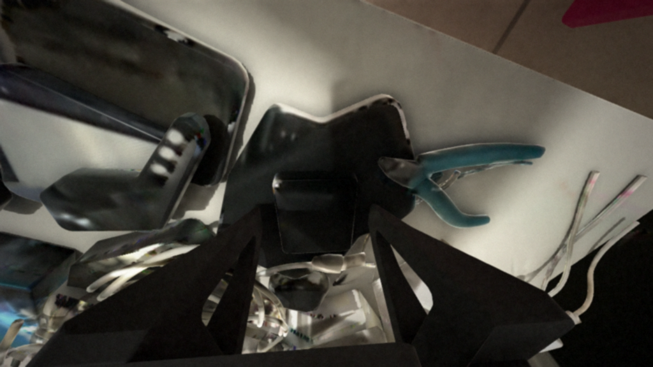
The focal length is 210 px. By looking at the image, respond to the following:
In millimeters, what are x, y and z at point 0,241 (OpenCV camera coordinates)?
(-198, 35, 128)

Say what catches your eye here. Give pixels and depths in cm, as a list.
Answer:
- teal cutting pliers [481,152]: 11.2 cm
- white usb cable plug [321,262]: 14.1 cm

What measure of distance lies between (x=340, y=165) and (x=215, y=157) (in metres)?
0.06

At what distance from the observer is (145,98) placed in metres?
0.09

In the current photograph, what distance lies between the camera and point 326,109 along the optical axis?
4.09 inches

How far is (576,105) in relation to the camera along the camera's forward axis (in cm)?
11.1

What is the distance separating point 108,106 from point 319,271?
161 millimetres

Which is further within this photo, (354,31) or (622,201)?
(622,201)

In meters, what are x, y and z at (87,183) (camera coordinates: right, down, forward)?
(-0.099, 0.000, 0.087)

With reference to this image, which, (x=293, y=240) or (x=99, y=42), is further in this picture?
(x=293, y=240)

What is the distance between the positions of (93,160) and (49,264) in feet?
0.34

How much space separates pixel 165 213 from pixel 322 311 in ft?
0.51

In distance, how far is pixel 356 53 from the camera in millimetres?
92

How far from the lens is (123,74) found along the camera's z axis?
0.08 metres

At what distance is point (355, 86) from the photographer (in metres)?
0.10

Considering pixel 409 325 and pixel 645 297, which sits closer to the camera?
pixel 409 325

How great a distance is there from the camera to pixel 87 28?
2.90 inches

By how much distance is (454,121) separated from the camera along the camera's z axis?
0.11 metres
